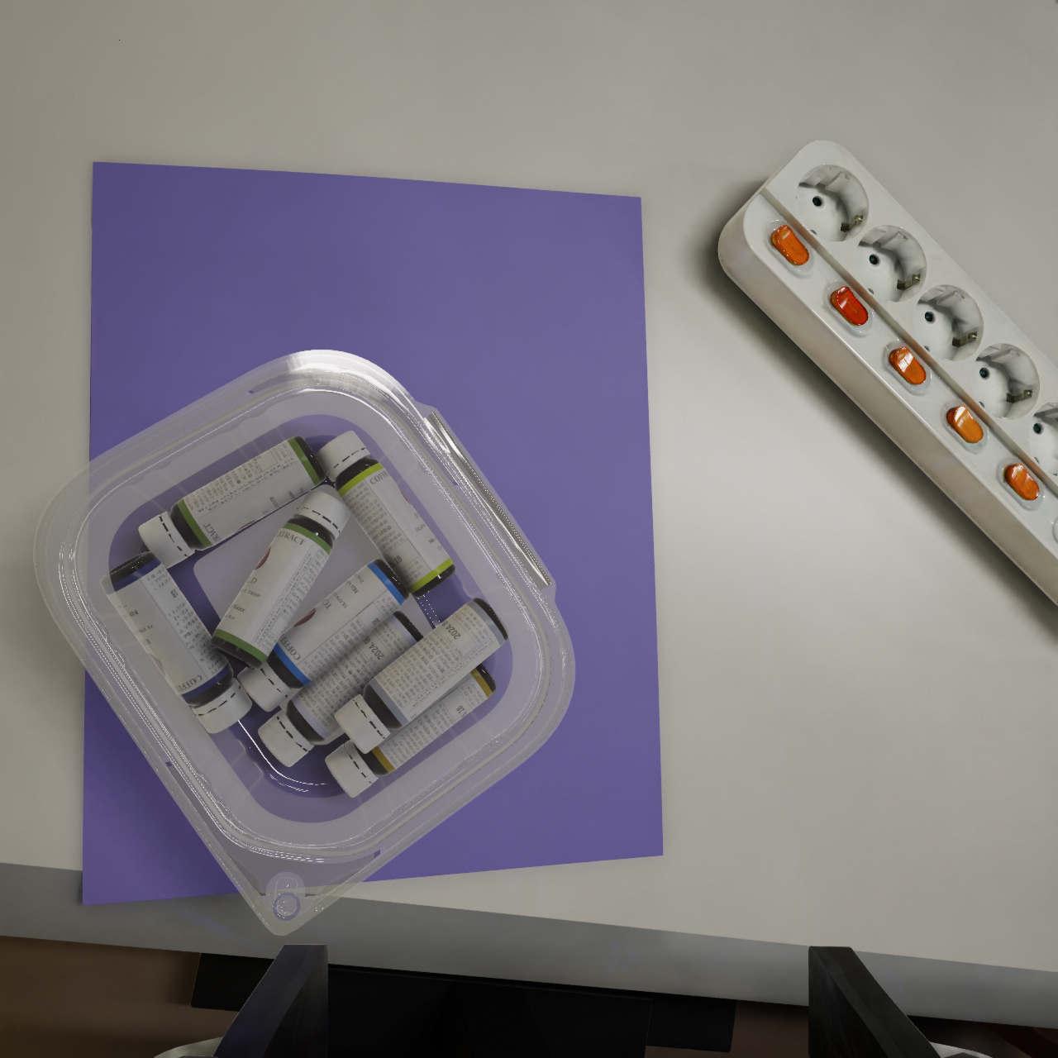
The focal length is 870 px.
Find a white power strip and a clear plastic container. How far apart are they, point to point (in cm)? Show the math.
White power strip: at (917, 318), depth ≈ 45.1 cm
Clear plastic container: at (387, 612), depth ≈ 33.6 cm
Offset across the image ≈ 29.3 cm
Depth offset = 45.1 - 33.6 = 11.5 cm
Distance = sqrt(offset across the image^2 + depth offset^2) = sqrt(29.3^2 + 11.5^2) = 31.5 cm
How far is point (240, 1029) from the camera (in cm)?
12.4
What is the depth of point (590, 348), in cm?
43.4
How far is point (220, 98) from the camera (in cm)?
41.0
